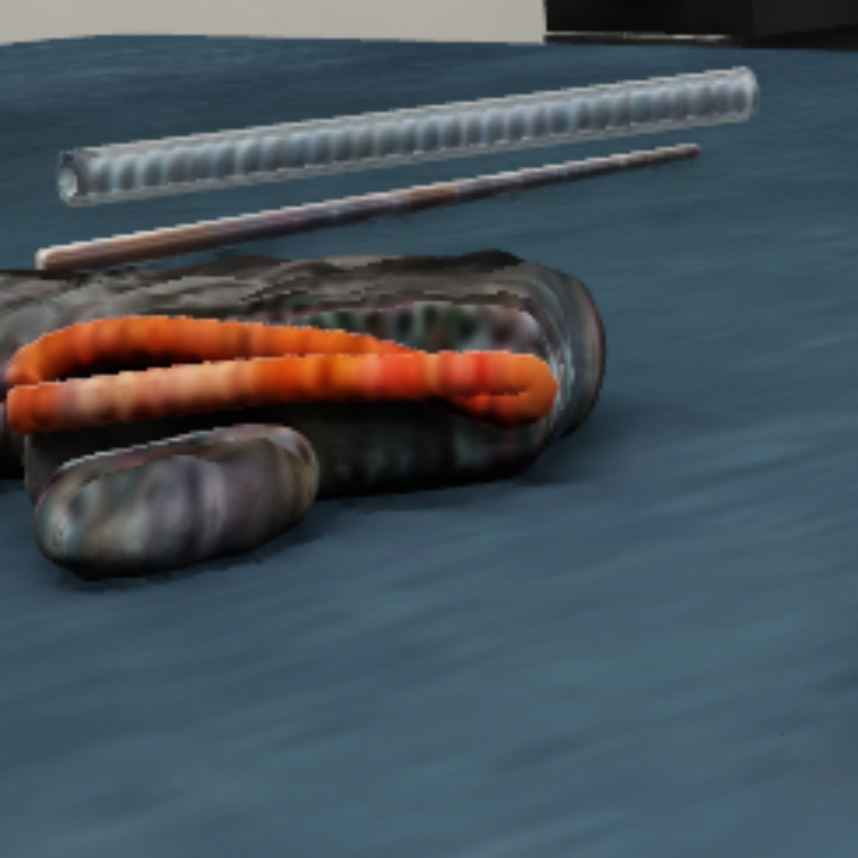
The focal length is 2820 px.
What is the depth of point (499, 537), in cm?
33.0
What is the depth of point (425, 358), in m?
0.351
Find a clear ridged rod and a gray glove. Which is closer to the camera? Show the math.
Clear ridged rod: at (120, 162), depth ≈ 69.9 cm
Gray glove: at (309, 358), depth ≈ 35.1 cm
Comparison: 35.1 < 69.9
Closer to the camera: gray glove
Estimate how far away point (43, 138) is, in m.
0.906
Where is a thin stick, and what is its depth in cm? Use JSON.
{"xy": [187, 239], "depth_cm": 59.3}
